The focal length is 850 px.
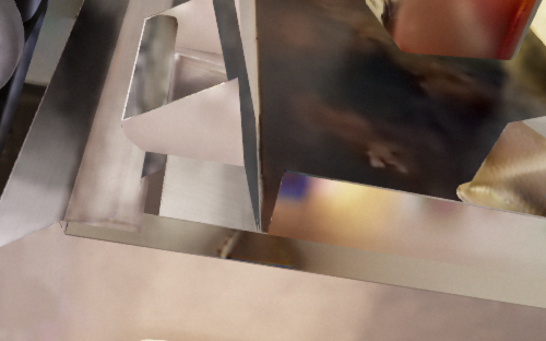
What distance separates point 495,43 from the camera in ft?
2.61

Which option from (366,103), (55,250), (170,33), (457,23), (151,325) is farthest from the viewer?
(457,23)

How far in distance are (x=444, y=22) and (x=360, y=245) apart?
33.7cm

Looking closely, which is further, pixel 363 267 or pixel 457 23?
pixel 457 23

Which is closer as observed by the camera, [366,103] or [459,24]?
[366,103]

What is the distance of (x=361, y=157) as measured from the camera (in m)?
0.61

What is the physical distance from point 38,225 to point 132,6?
0.29 m

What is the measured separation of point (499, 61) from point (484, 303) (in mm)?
395

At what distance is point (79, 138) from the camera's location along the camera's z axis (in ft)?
1.70

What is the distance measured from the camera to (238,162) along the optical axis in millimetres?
482

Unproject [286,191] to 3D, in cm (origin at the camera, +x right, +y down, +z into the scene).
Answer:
(0.8, 1.2, 47.5)

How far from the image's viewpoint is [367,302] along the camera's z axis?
0.48 meters

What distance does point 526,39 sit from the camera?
891mm

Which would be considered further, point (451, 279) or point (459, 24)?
point (459, 24)

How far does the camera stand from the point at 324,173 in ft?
1.91

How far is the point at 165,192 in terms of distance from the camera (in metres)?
0.51

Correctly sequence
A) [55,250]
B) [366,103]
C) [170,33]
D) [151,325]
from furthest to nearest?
[366,103]
[170,33]
[151,325]
[55,250]

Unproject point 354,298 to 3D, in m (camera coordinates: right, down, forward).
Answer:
(0.046, 0.072, 0.481)

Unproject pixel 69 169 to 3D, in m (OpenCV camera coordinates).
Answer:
(-0.118, 0.000, 0.489)

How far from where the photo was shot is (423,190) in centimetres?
59.1

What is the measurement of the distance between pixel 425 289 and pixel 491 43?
38.4 cm

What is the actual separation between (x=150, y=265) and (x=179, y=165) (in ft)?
0.31

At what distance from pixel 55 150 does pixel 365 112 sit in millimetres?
258
